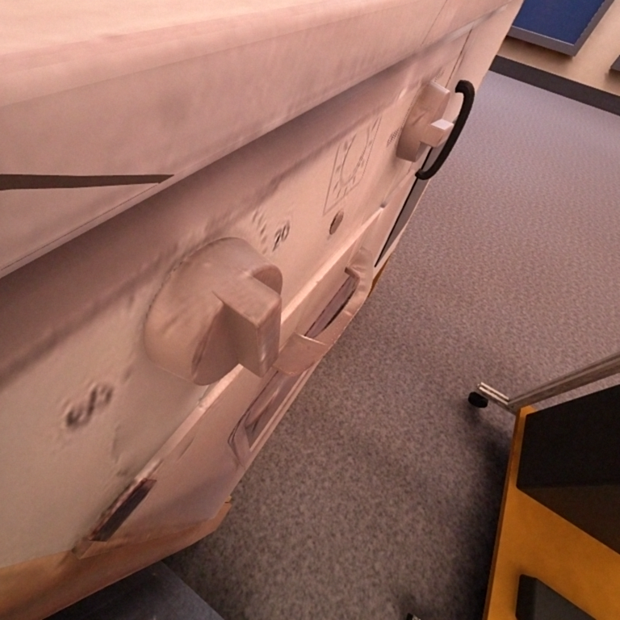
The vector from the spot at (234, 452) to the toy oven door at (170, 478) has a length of 10.3 centimeters.
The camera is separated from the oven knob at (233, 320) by 6.7 centimeters.
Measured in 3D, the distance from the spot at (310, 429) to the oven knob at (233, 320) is 60.8 centimeters.
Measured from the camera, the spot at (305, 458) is 58.5 centimeters away.
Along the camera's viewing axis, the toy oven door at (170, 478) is 12.3 centimeters out.
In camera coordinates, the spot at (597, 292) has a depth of 100.2 centimeters.
